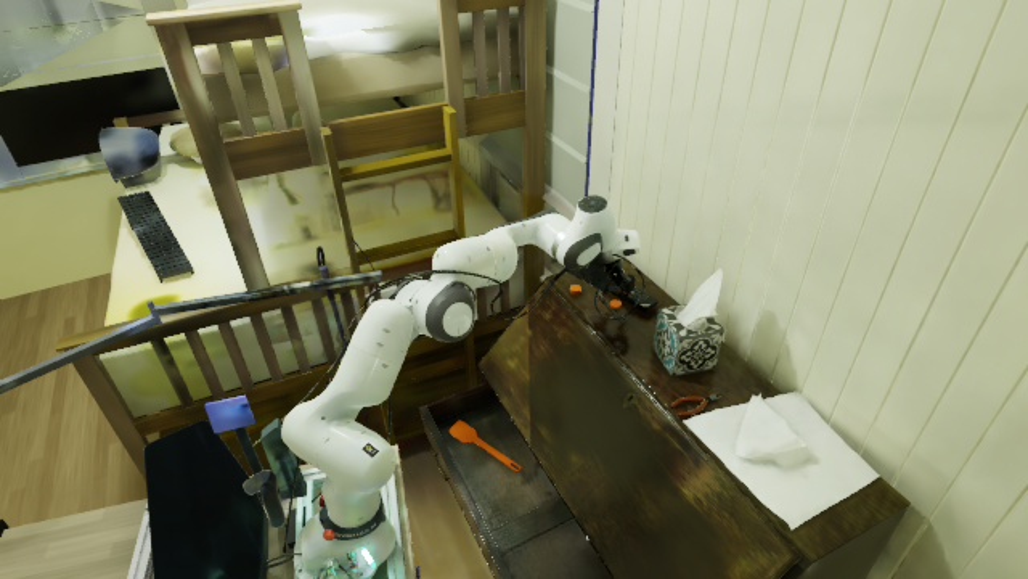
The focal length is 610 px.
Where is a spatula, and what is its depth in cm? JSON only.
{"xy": [461, 430], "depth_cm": 184.2}
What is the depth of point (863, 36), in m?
1.05
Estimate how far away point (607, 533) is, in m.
1.39
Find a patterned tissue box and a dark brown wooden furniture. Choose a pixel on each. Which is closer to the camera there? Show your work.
Patterned tissue box: pixel (688, 335), depth ≈ 141.7 cm
Dark brown wooden furniture: pixel (694, 526), depth ≈ 126.5 cm
Comparison: 126.5 < 141.7
Answer: dark brown wooden furniture
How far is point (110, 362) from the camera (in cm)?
197.8
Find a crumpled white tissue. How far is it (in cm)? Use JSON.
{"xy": [760, 430], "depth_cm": 133.0}
